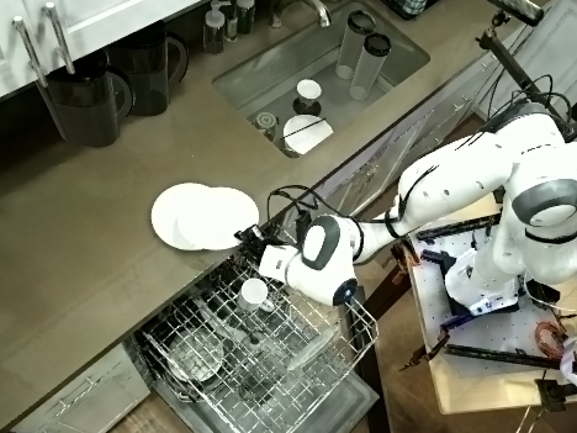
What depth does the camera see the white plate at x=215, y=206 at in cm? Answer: 122.9
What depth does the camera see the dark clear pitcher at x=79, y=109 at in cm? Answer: 116.4
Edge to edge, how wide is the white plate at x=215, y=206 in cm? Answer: 20.2
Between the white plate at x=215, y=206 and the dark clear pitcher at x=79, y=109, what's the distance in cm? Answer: 39.7
